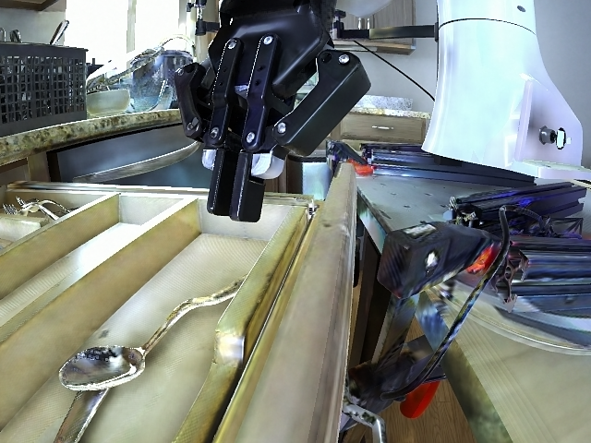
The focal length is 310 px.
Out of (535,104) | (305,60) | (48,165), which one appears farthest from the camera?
(48,165)

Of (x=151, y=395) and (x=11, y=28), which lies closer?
(x=151, y=395)

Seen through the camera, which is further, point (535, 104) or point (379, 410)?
point (535, 104)

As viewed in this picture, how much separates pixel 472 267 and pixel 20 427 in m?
0.250

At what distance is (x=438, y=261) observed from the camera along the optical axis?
0.127 metres

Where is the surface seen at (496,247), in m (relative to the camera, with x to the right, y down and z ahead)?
(0.122, 0.016, 0.157)

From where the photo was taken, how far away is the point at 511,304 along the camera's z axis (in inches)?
4.82

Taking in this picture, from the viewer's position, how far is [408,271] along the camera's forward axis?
119 mm

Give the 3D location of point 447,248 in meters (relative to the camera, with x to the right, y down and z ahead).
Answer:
(0.069, 0.012, 0.127)

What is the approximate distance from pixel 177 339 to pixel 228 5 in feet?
0.643

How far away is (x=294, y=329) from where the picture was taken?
0.074 m

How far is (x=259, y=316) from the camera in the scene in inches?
5.15

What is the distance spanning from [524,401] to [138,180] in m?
0.735

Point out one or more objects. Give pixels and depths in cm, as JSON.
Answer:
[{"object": "silver small spoon", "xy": [110, 369], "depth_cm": 11.4}]

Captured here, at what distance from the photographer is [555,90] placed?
0.204 metres

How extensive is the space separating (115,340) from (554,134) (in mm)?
369

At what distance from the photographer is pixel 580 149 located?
0.230m

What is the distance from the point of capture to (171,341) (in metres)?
0.143
